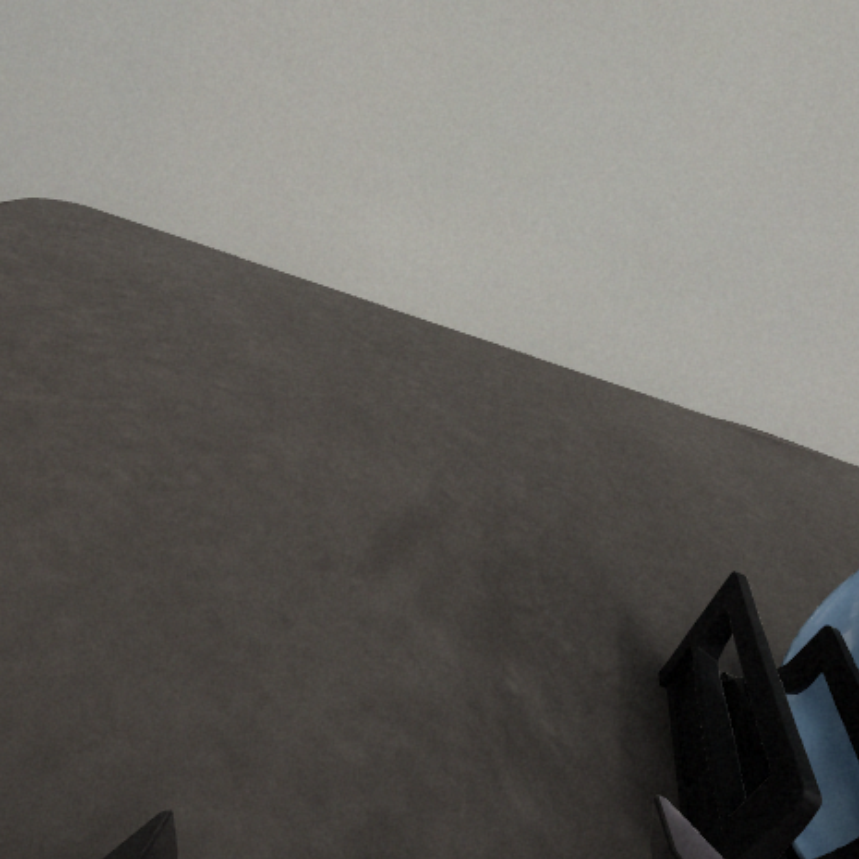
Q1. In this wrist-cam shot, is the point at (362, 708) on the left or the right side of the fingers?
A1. Left.

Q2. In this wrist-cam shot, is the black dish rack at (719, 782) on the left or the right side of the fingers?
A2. Right.

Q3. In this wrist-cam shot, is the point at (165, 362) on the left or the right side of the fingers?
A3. Left.

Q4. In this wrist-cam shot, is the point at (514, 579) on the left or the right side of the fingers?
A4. Right.

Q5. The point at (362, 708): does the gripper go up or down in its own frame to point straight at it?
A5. Down.

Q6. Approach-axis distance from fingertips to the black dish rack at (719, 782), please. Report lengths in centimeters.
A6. ~10.6 centimeters.

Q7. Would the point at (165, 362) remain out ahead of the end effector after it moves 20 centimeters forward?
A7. Yes.

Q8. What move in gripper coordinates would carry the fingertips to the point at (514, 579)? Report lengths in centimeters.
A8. 4.2 centimeters to the right, 6.1 centimeters down and 23.8 centimeters forward.

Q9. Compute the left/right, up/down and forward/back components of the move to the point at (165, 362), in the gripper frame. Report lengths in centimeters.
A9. 20.7 centimeters to the left, 6.1 centimeters up and 34.5 centimeters forward.

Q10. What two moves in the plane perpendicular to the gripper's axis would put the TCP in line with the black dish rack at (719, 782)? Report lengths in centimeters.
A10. 11.1 centimeters to the right and 8.5 centimeters down.

